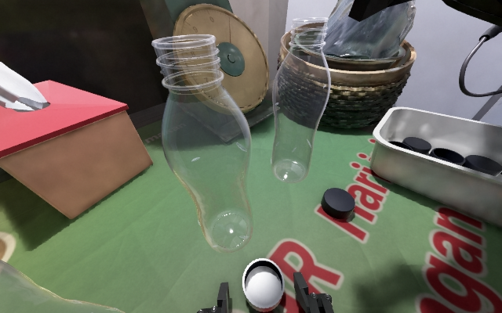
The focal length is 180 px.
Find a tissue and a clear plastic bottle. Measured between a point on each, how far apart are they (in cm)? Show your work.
Tissue: pixel (23, 90), depth ≈ 23.3 cm
Clear plastic bottle: pixel (292, 135), depth ≈ 22.5 cm
Gap in the image plane ≈ 35.7 cm
Depth gap = 23.3 - 22.5 = 0.8 cm
Total distance = √(gap in the image plane² + depth gap²) = √(35.7² + 0.8²) = 35.7 cm
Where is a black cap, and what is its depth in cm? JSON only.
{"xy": [342, 203], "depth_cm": 23.2}
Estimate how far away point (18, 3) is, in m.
0.400
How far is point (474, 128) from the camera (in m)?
0.280
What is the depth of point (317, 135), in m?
0.384
